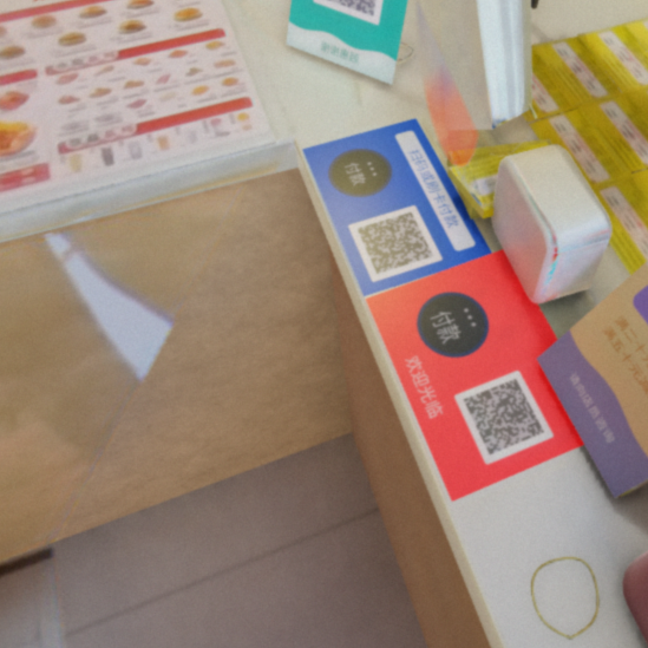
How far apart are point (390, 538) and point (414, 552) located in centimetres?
34.7

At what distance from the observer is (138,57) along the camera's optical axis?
26.06 inches

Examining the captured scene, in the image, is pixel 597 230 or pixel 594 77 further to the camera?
pixel 594 77

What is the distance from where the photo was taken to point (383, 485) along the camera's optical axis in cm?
107.3

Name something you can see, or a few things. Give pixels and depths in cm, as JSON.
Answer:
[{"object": "small white box", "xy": [552, 200], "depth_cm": 43.8}]

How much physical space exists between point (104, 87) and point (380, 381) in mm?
391

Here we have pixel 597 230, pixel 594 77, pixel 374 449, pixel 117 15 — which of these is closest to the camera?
pixel 597 230

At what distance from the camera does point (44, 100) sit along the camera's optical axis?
0.641 m

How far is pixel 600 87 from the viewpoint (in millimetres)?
602

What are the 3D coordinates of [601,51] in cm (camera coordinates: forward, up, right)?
(62.6, 27.2, 27.7)

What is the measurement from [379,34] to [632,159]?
25.4 cm

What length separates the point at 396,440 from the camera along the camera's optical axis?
0.754m

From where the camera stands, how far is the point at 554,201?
43.7 centimetres

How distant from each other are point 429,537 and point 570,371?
351mm

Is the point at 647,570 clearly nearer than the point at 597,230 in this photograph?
Yes

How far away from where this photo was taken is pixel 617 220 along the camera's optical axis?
529 mm

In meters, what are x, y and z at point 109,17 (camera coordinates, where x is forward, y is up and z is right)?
(0.694, 0.311, -0.213)

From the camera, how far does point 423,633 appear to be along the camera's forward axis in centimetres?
119.2
